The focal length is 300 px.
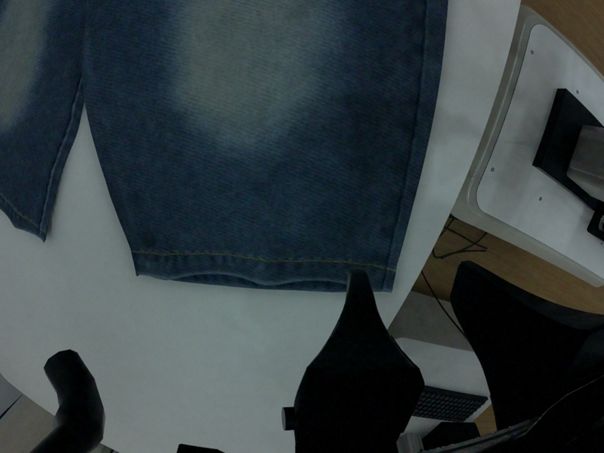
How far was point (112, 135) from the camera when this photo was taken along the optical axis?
0.152 metres

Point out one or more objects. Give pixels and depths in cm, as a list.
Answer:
- keyboard [455, 407]: 70.2 cm

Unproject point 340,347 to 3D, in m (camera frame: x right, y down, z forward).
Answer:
(0.009, 0.027, 0.062)

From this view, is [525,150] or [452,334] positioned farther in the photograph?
[452,334]

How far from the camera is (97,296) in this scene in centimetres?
21.8

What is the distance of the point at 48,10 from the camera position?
12.4 centimetres

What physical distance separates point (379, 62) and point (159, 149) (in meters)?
0.136

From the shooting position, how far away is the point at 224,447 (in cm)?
29.7

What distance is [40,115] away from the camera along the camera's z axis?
0.155 m

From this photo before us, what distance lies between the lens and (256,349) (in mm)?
224

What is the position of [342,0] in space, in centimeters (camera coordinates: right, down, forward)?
(2.2, -12.3, 12.9)

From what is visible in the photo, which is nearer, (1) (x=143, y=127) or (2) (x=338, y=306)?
(1) (x=143, y=127)

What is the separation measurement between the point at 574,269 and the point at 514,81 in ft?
1.732

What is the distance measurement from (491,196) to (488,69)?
43.2 cm

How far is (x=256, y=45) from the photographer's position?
0.142m

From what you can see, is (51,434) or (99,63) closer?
(51,434)

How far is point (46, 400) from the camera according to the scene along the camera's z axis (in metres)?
0.329
